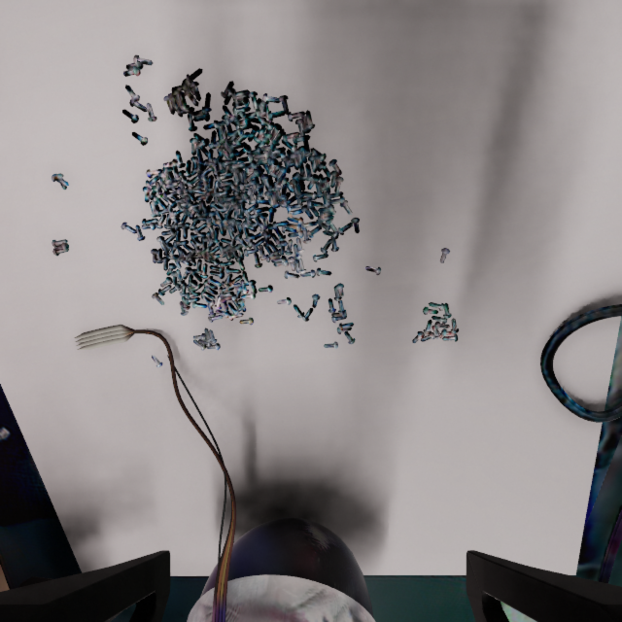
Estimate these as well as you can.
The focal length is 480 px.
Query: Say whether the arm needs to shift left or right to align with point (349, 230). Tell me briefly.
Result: Relative to my fingers, point (349, 230) is on my right.
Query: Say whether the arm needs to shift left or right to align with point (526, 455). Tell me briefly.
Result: Relative to my fingers, point (526, 455) is on my right.
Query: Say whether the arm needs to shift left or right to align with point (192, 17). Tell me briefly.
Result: Relative to my fingers, point (192, 17) is on my left.
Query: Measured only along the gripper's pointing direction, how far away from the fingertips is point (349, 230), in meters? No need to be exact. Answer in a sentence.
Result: Projected onto the approach axis, the distance from the fingertips to point (349, 230) comes to 0.07 m.
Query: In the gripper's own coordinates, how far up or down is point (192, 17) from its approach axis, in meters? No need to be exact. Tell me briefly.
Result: Move 0.21 m up.
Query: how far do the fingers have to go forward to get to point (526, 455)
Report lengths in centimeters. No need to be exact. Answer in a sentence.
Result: The fingertips would draw level with point (526, 455) after a forward move of 12 cm.
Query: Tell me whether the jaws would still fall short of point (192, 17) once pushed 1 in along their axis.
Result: yes
